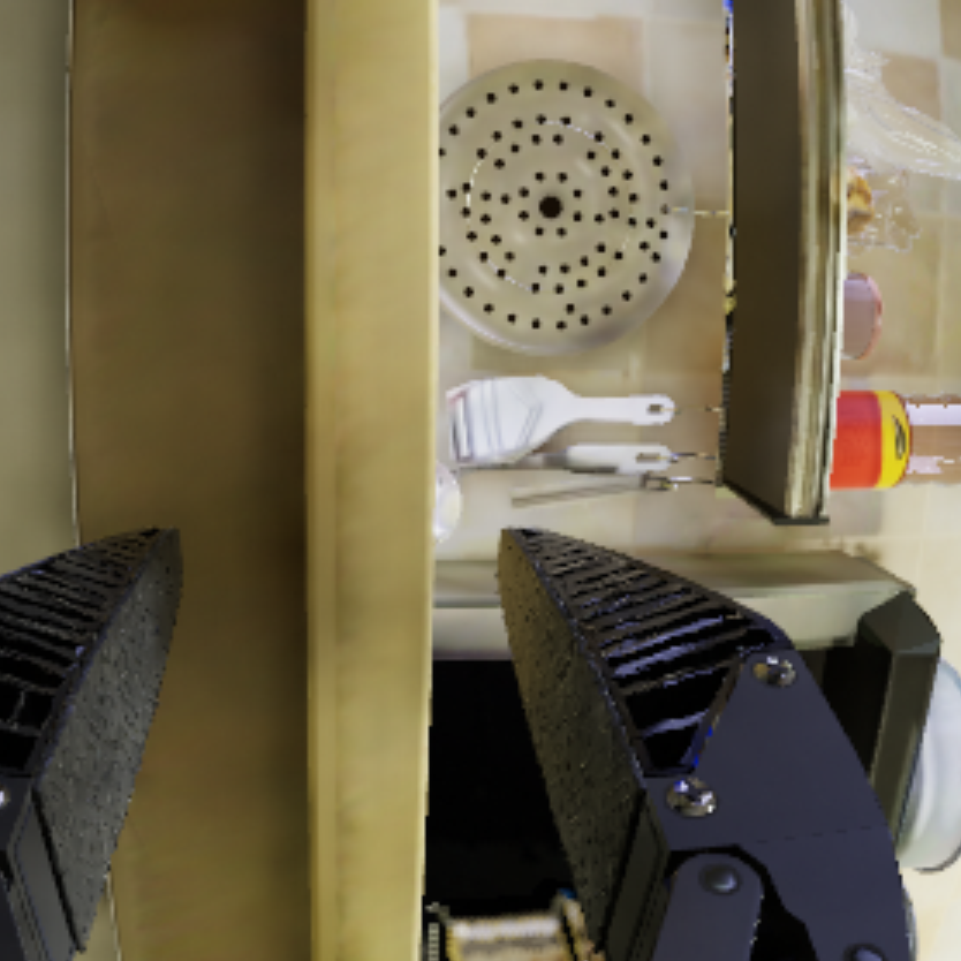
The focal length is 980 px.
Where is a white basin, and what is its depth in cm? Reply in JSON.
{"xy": [945, 793], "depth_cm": 65.1}
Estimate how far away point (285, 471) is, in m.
0.19
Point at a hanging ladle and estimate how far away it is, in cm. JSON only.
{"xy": [606, 464], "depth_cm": 77.8}
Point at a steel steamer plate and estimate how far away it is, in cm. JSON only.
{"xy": [579, 254], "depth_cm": 74.6}
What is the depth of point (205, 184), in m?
0.18
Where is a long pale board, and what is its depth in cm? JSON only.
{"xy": [378, 178], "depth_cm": 11.7}
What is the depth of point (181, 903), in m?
0.20
